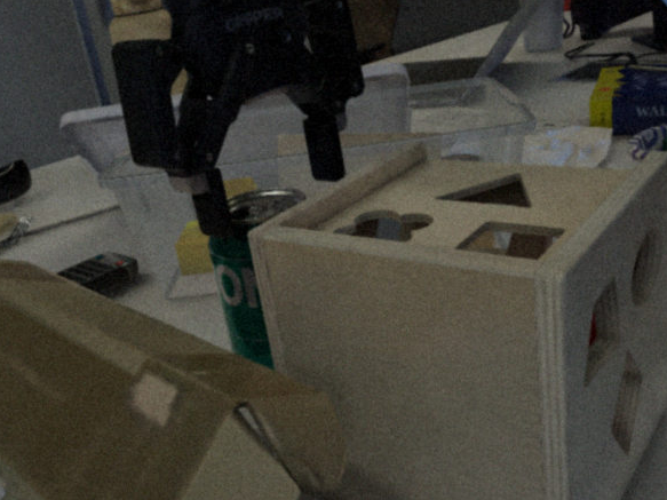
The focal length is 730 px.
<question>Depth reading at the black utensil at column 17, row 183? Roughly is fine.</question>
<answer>94 cm.</answer>
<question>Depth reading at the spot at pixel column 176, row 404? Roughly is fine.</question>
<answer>25 cm.</answer>
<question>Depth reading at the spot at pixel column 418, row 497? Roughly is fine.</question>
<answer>32 cm.</answer>
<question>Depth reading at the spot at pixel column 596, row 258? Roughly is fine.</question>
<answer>26 cm.</answer>
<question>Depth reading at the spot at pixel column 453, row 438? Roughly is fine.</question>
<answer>29 cm.</answer>
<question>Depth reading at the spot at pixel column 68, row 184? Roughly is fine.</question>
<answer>101 cm.</answer>
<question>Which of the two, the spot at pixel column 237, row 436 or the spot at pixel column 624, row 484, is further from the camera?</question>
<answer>The spot at pixel column 624, row 484.</answer>
